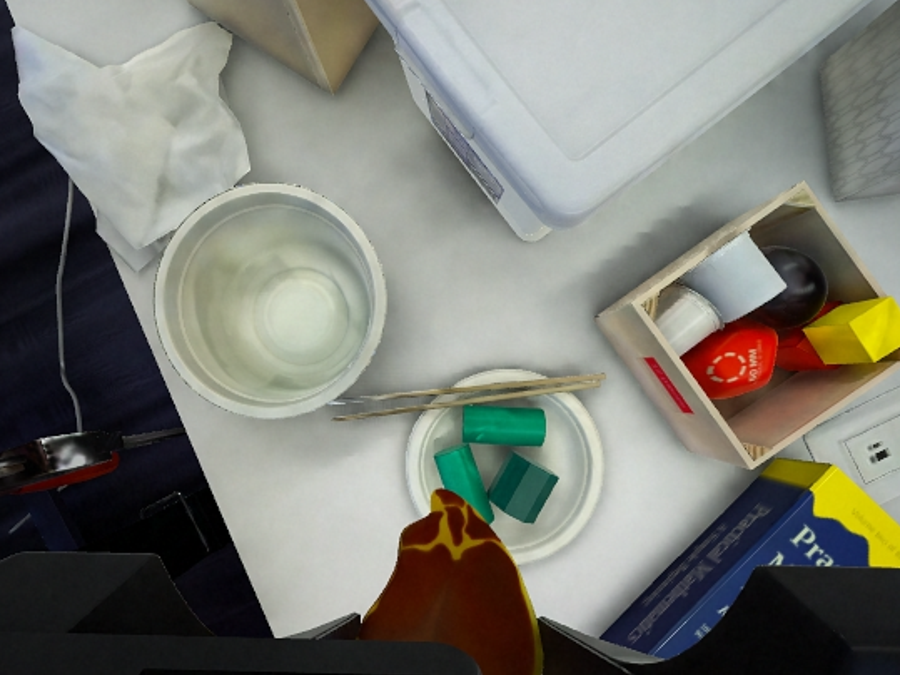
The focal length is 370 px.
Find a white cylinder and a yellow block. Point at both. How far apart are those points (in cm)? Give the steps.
White cylinder: at (735, 263), depth: about 22.7 cm
Yellow block: at (869, 326), depth: about 22.1 cm
Offset across the image: about 8.5 cm
Depth offset = 22.7 - 22.1 = 0.6 cm
Distance = sqrt(offset across the image^2 + depth offset^2) = sqrt(8.5^2 + 0.6^2) = 8.5 cm
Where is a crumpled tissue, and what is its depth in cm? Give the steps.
Location: (186, 151)
Opposite edges: (50, 152), (240, 125)
Apparent span = sqrt((240 - 50)^2 + (152 - 125)^2) = 192 px
True span: about 13.3 cm
Depth = focal length * true span / apparent span = 370 * 13.3 / 192 = 25.6 cm
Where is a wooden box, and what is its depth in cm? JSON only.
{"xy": [750, 416], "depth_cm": 27.6}
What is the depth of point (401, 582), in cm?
14.8
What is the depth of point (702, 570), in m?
0.271
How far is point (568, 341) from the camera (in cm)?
29.7
